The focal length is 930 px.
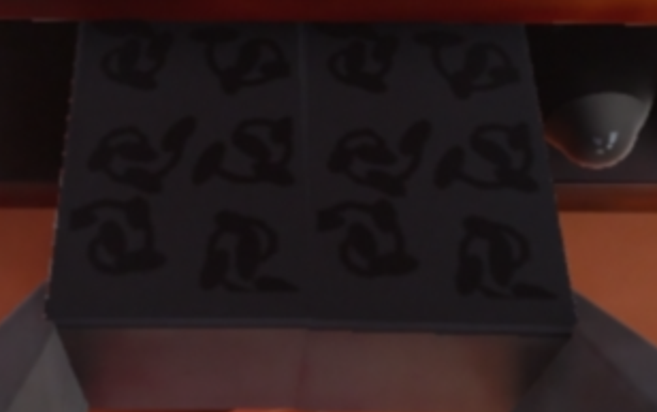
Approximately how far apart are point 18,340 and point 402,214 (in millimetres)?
34

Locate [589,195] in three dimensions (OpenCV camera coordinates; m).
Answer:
(0.033, -0.002, 0.124)

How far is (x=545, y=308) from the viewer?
0.079 metres

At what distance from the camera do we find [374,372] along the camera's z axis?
8.6 centimetres

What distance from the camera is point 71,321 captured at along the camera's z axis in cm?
7.5

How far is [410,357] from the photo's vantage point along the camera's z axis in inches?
3.25

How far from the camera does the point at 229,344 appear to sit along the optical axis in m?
0.080

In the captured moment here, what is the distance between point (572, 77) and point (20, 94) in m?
0.070

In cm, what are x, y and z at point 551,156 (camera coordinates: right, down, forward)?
(2.9, -0.6, 12.3)

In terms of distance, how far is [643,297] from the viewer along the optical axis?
183mm

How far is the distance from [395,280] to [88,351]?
0.089ft

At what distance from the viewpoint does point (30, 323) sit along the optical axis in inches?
2.92

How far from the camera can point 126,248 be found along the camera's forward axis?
79 millimetres

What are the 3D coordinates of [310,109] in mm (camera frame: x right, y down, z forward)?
(-2, -9, 87)

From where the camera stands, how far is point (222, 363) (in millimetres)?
84

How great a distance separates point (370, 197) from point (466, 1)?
2.2cm
